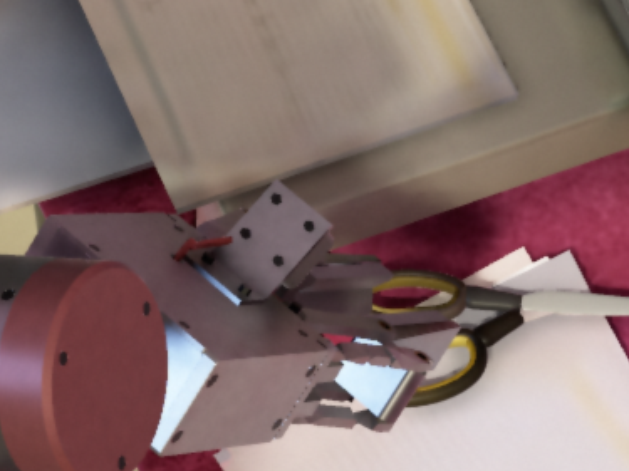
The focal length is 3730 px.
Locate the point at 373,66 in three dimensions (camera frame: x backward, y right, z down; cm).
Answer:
(-151.7, 2.4, -6.9)

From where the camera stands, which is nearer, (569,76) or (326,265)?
(326,265)

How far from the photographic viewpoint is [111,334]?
41.46 inches

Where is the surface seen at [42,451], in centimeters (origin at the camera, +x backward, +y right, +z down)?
(-103.5, -7.5, 6.0)

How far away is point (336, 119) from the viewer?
1.503 m

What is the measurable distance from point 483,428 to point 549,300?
6.3 centimetres

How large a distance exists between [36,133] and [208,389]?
368 mm

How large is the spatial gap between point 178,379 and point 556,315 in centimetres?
33.7

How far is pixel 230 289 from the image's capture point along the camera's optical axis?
1267 mm

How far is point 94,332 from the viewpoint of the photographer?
1.045 m

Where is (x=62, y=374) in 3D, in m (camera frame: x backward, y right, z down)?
(-1.032, -0.070, 0.039)

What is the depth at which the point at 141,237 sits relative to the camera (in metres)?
1.270

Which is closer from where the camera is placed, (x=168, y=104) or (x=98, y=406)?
(x=98, y=406)

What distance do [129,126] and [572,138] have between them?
18.8 cm

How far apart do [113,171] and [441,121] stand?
0.477ft

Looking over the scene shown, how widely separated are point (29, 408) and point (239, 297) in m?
0.242

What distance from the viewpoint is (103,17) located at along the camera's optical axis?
1.526 meters

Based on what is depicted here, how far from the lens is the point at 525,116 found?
151.1 centimetres

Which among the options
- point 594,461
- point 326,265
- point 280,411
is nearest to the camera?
point 280,411

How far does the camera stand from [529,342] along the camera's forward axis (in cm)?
151.6

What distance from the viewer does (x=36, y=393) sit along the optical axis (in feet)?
3.371

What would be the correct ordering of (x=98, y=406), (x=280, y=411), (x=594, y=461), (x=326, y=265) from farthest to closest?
(x=594, y=461) → (x=326, y=265) → (x=280, y=411) → (x=98, y=406)

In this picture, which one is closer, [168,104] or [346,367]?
[346,367]
